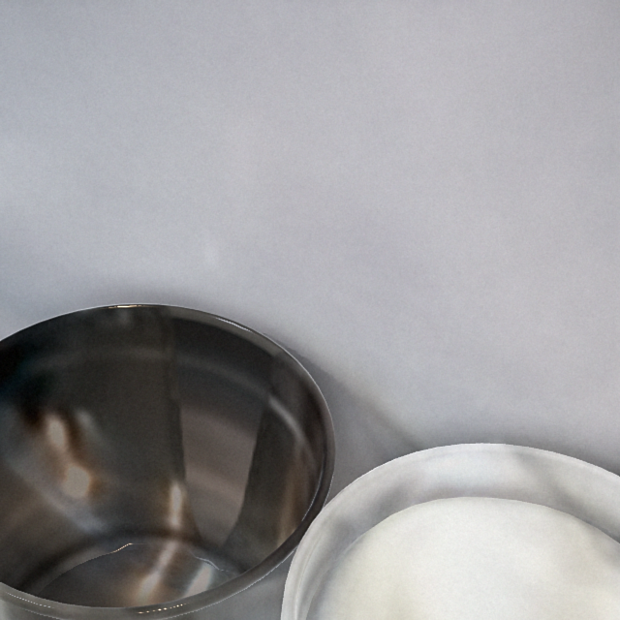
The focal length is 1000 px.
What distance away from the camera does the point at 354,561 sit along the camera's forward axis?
17.5cm

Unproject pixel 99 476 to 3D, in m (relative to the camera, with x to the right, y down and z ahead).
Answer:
(-0.052, 0.041, 0.245)

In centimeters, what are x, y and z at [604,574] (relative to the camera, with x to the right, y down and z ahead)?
(5.1, 4.6, 17.5)

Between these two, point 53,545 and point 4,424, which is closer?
point 4,424

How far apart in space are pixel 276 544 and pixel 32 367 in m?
0.07

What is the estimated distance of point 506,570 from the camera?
0.560 ft

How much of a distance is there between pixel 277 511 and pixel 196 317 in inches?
1.98

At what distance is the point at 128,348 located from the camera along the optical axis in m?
0.22

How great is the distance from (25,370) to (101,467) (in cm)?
4.0

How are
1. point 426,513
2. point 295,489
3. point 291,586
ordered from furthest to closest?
point 295,489 → point 426,513 → point 291,586

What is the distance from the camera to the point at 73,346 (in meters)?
0.22

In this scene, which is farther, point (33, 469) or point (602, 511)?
point (33, 469)

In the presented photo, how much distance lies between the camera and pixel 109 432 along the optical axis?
0.24 metres

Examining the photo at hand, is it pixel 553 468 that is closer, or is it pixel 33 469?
pixel 553 468

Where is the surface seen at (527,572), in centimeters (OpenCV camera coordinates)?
(3.7, 4.5, 17.2)

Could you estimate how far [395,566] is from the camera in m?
0.17

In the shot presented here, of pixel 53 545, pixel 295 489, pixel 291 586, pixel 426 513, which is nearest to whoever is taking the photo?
pixel 291 586

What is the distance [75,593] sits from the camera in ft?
0.82

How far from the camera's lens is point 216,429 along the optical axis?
0.764 feet

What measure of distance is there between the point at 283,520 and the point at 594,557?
0.248 feet

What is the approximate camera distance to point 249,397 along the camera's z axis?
0.22 metres

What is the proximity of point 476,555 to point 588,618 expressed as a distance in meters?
0.02
